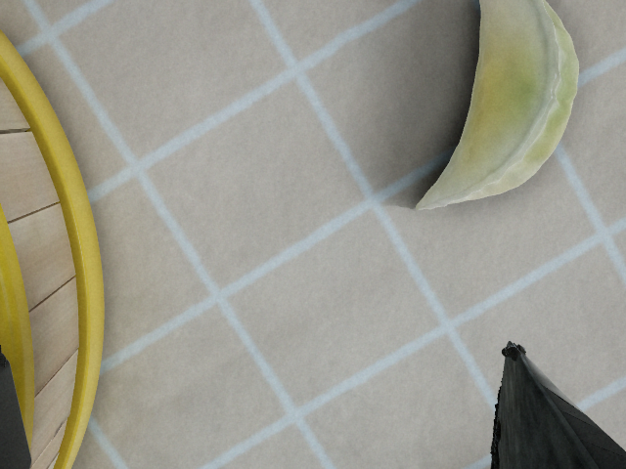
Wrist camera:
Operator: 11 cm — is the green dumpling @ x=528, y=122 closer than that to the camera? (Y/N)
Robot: N
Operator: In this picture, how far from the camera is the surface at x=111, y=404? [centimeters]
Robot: 20.1
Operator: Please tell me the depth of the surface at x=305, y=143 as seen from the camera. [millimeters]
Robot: 193
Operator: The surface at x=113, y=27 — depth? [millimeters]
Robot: 187
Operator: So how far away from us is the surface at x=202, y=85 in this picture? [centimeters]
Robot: 19.0
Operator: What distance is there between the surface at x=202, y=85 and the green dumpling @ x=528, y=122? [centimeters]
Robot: 8.0
